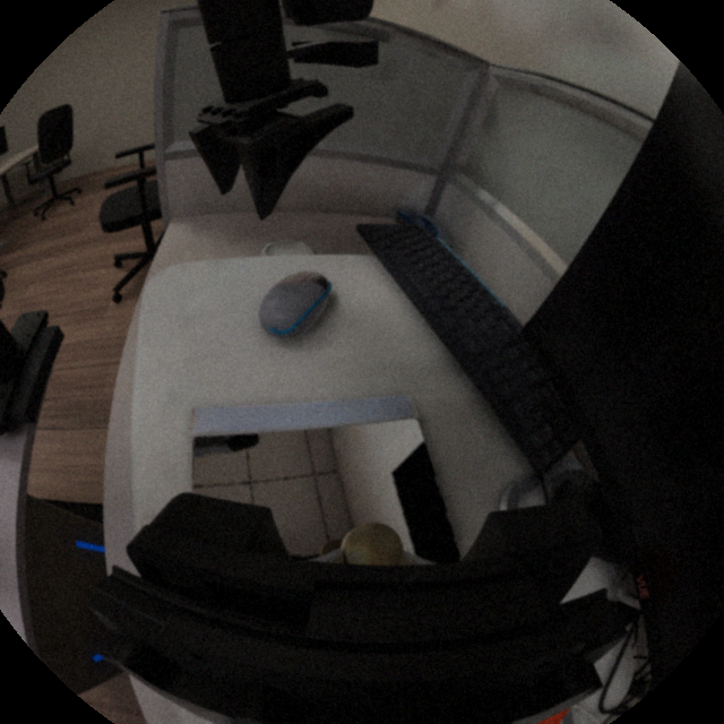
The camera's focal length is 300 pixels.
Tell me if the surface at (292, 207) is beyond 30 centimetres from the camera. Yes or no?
yes

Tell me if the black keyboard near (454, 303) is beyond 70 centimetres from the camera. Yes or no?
no

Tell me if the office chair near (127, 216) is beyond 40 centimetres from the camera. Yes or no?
yes

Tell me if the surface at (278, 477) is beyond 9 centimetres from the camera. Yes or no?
yes

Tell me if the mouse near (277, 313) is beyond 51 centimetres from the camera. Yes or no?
no

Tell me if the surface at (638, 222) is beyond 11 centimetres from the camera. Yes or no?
yes

